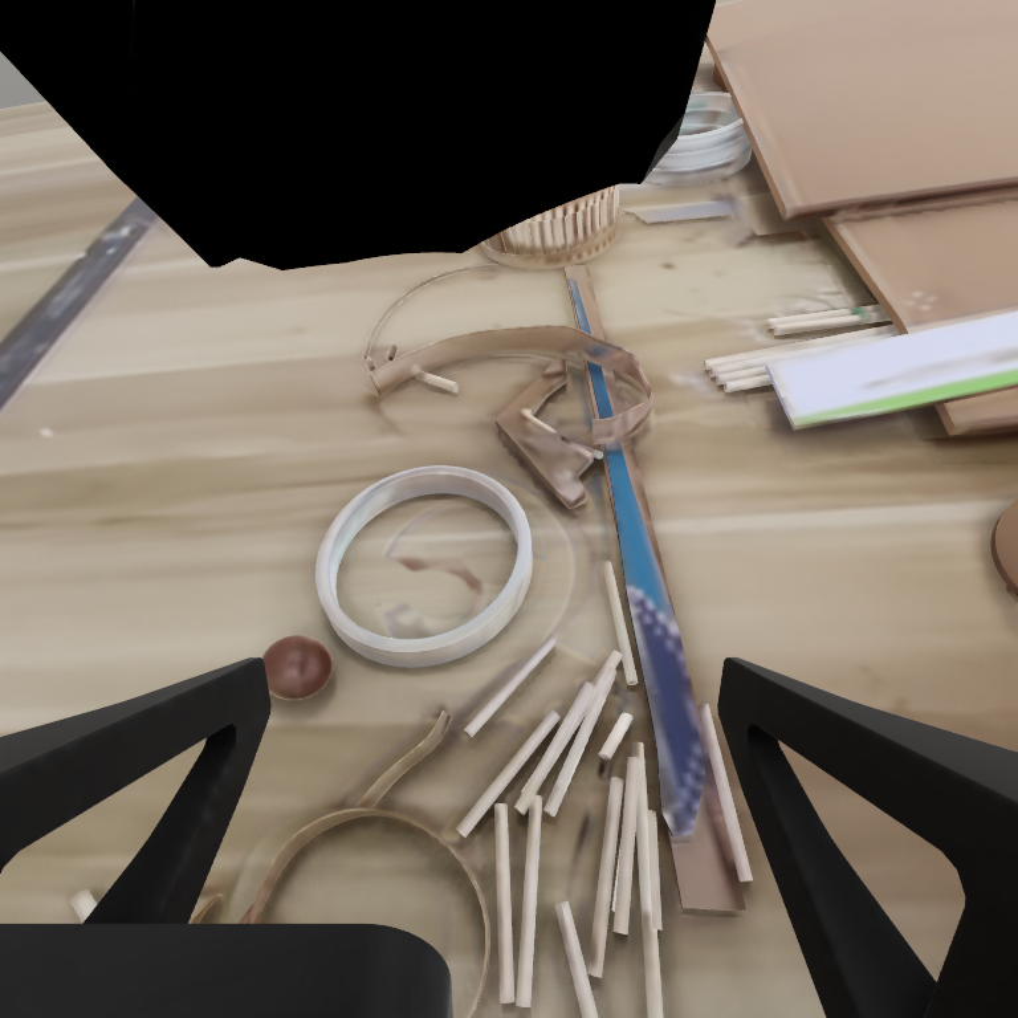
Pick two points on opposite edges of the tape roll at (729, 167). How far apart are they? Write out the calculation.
True size ≈ 7.5 cm
Edge pixels: (652, 182), (750, 157)
Size in pixels = √((750 - 652)² + (182 - 157)²) = 101 px
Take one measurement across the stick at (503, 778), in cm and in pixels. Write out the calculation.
True size ≈ 4.7 cm
Edge pixels: (460, 833), (556, 713)
Size in pixels = √((556 - 460)² + (833 - 713)²) = 154 px
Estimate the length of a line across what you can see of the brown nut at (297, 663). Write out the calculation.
True size ≈ 2.3 cm
Edge pixels: (292, 635), (304, 698)
Size in pixels = √((304 - 292)² + (698 - 635)²) = 64 px
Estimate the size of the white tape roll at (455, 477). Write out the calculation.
True size ≈ 9.0 cm
Edge pixels: (327, 615), (525, 516)
Size in pixels = √((525 - 327)² + (615 - 516)²) = 221 px
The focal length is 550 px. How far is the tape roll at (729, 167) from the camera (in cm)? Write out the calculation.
Distance = focal length · true size / size in pixels = 550 · 7.5 / 101 = 40.8 cm
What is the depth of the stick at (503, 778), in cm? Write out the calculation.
Distance = focal length · true size / size in pixels = 550 · 4.7 / 154 = 16.8 cm
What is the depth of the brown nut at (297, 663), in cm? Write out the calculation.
Distance = focal length · true size / size in pixels = 550 · 2.3 / 64 = 19.8 cm
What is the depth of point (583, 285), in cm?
34.9
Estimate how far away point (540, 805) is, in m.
0.173
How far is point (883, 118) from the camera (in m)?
0.367
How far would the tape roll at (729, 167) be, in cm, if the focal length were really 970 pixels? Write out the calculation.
Distance = focal length · true size / size in pixels = 970 · 7.5 / 101 = 72.0 cm
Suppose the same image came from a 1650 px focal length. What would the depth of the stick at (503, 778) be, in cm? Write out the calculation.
Distance = focal length · true size / size in pixels = 1650 · 4.7 / 154 = 50.4 cm
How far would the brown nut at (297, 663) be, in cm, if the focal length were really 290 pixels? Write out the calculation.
Distance = focal length · true size / size in pixels = 290 · 2.3 / 64 = 10.4 cm
